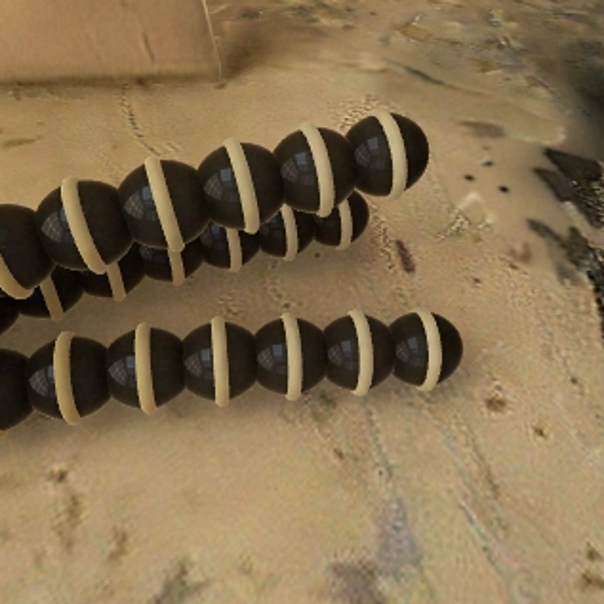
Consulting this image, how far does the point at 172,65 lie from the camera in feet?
1.105

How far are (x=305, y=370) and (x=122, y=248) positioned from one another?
6.6 centimetres

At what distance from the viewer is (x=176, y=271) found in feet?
0.740

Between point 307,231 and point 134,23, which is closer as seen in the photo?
point 307,231

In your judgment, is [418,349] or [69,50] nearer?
[418,349]

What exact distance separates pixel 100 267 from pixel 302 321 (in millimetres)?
65

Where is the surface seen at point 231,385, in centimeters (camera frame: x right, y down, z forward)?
(-2.2, 2.6, 19.0)

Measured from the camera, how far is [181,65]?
338mm

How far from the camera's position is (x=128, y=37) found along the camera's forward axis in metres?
0.325

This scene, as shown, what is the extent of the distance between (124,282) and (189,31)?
6.93 inches

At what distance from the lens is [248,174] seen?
168 millimetres

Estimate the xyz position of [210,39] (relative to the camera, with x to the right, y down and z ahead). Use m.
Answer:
(-0.050, -0.145, 0.332)

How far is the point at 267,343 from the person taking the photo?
0.193 m

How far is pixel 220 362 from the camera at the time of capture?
0.186 metres

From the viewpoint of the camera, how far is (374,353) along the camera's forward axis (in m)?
0.195

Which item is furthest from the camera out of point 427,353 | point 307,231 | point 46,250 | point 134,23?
point 134,23

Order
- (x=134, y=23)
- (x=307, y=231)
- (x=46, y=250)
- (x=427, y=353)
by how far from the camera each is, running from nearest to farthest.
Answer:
(x=46, y=250)
(x=427, y=353)
(x=307, y=231)
(x=134, y=23)

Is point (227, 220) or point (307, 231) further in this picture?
point (307, 231)

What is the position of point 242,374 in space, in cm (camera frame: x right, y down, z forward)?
(-1.8, 2.2, 19.1)

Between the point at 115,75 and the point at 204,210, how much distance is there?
0.674ft

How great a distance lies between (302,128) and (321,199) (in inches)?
0.86

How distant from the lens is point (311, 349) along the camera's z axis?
19.3 centimetres
